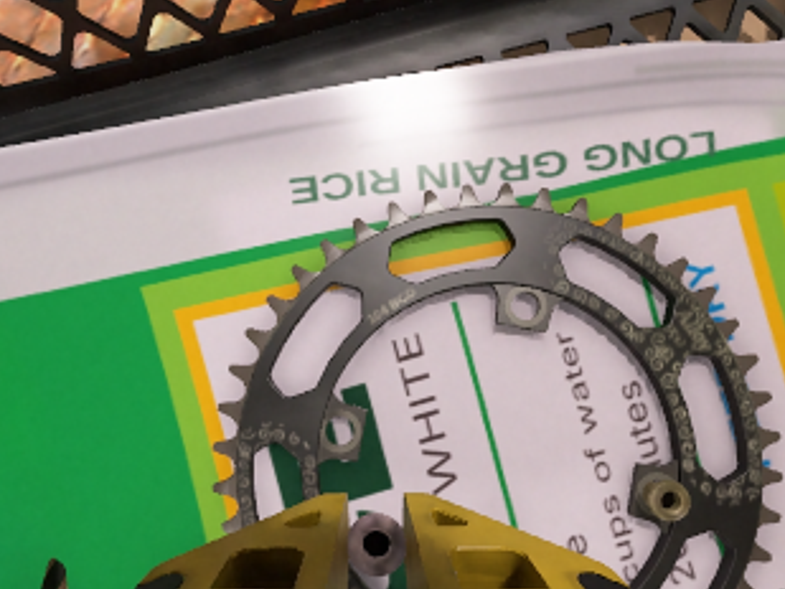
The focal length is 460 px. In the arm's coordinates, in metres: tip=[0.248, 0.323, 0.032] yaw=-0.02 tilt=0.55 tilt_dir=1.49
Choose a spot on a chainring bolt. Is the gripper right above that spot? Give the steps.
Chainring bolt: pixel (661, 493)
Where the gripper would land: (368, 463)
Offset right in the image ≈ 0.085 m
Offset up in the image ≈ -0.008 m
Image right, in the arm's axes = (cos(yaw), sin(yaw)) = (cos(-0.02), sin(-0.02)) = (1.000, -0.020)
Image up, in the arm's axes = (-sin(yaw), cos(yaw)) = (0.020, 1.000)
Move = offset right × image right + offset up × image up = 0.085 × (1.000, -0.020) + (-0.008) × (0.020, 1.000) = (0.085, -0.010) m
New position = tip + move = (0.248, 0.323) + (0.085, -0.010) = (0.333, 0.313) m
Length of the move = √(0.085² + (-0.010)²) = 0.086 m
Lined up (within 0.02 m)? 0.086 ≥ 0.02, so no
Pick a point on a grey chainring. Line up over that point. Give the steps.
Grey chainring: pixel (301, 425)
Where the gripper would land: (368, 463)
Offset right in the image ≈ -0.020 m
Offset up in the image ≈ 0.013 m
Image right, in the arm's axes = (cos(yaw), sin(yaw)) = (cos(-0.02), sin(-0.02)) = (1.000, -0.020)
Image up, in the arm's axes = (-sin(yaw), cos(yaw)) = (0.020, 1.000)
Move = offset right × image right + offset up × image up = -0.020 × (1.000, -0.020) + 0.013 × (0.020, 1.000) = (-0.020, 0.013) m
New position = tip + move = (0.248, 0.323) + (-0.020, 0.013) = (0.228, 0.336) m
Length of the move = √((-0.020)² + 0.013²) = 0.024 m
Lined up to begin with (within 0.02 m)? 0.024 ≥ 0.02, so no
